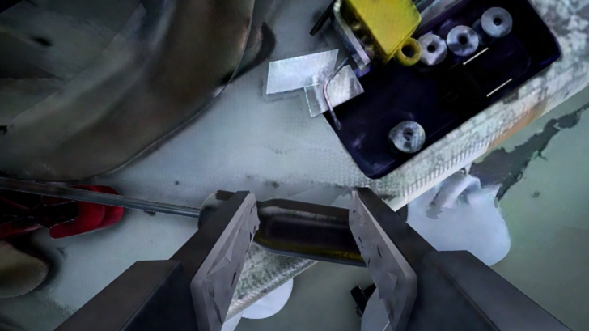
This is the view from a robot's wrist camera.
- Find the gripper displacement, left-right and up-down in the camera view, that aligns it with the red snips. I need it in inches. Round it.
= left 5, down 1
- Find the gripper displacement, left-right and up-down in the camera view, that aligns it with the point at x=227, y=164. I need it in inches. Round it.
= left 2, up 0
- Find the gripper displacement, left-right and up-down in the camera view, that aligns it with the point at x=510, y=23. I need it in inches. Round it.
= right 6, up 4
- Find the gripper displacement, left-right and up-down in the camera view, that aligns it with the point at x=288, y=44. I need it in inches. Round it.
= left 0, up 3
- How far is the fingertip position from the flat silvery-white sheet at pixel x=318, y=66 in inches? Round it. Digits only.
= 4
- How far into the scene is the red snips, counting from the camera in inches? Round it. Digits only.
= 4
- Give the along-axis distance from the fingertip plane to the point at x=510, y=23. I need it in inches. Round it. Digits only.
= 4
